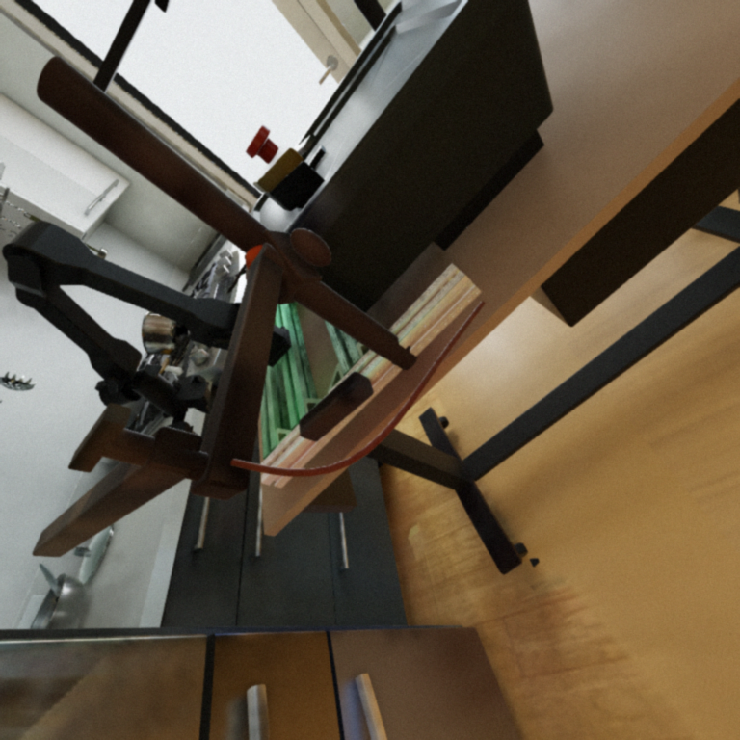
What distance separates the white cabinet door at (x=92, y=171) from the camera? I need it in inches. Number only.
Answer: 69.2
What distance is the point at (x=12, y=315) from the camera at? I need it in inches. Number only.
Answer: 55.3
Is the point at (x=459, y=105) or the point at (x=477, y=519) the nearer one?
Answer: point at (x=459, y=105)
Estimate the distance between the camera and the point at (x=267, y=133). I need it in inches. Number only.
Answer: 16.2
Compute the depth of the point at (x=109, y=639) in camera coordinates. I need it in inches. Number only.
Answer: 18.1
What's the distance to the point at (x=122, y=24) from the camera position? I need it in inches. Number only.
Answer: 30.5
In this image, is the point at (x=66, y=348) over 100 inches away from the camera? Write 1 for yes and 0 for no.
Answer: 0
